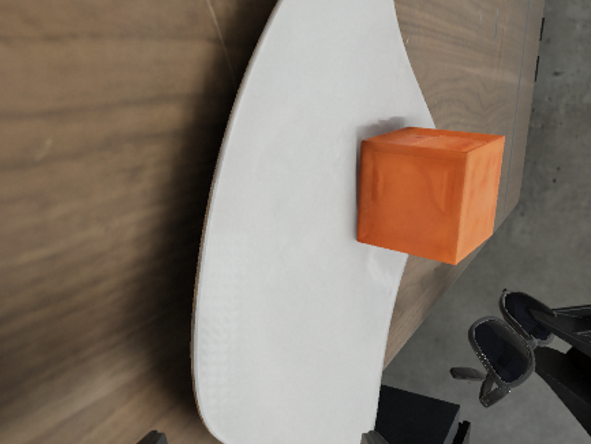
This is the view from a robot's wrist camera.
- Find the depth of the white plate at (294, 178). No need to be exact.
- 9 in
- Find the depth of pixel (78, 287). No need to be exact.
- 6 in
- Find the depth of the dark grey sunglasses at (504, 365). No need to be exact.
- 14 in
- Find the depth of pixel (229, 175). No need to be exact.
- 7 in
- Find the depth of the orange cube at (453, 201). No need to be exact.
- 10 in
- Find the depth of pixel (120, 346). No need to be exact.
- 6 in
